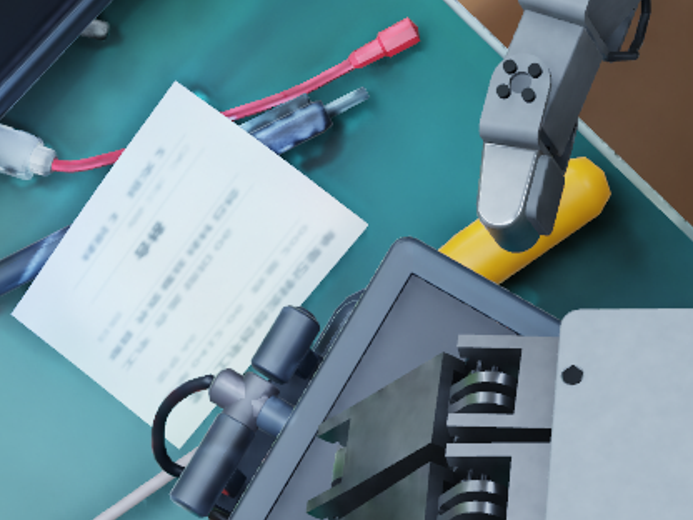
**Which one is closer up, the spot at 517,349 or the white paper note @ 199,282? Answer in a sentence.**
Pretty sure it's the spot at 517,349.

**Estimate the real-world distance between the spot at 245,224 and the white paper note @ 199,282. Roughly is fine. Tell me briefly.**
Looks like 2 centimeters.

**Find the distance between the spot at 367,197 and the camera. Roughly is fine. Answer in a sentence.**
It's about 142 centimeters away.

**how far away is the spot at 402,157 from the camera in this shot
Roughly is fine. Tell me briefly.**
About 142 centimeters from the camera.

